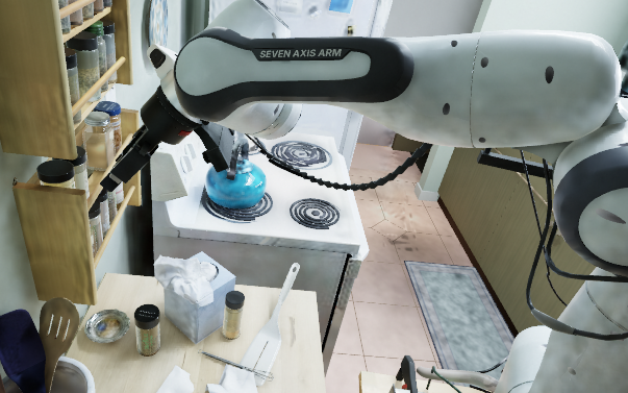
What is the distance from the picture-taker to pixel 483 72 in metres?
0.400

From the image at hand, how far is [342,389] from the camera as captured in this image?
1975mm

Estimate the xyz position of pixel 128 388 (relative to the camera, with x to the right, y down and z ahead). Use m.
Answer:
(-0.359, 0.371, 0.822)

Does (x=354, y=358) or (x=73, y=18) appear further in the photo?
(x=354, y=358)

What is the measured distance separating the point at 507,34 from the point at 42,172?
614 millimetres

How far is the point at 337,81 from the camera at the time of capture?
414 mm

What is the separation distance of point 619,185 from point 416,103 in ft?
0.553

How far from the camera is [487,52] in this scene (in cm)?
40.3

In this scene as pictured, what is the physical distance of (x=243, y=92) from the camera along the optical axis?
444 mm

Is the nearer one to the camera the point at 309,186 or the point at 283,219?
the point at 283,219

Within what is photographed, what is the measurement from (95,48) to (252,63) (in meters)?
0.392

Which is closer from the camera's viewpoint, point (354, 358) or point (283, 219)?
point (283, 219)

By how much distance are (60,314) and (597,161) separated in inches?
27.16

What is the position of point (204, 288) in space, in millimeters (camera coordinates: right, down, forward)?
(-228, 190, 898)

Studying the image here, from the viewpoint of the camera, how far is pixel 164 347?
0.914 metres

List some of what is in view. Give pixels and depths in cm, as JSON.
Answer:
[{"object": "wooden spice shelf", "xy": [11, 3], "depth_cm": 48.0}, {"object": "black lid spice jar", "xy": [231, 330], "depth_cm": 94.8}]

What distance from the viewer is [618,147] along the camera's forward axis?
0.366 m

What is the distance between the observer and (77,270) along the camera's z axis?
0.695m
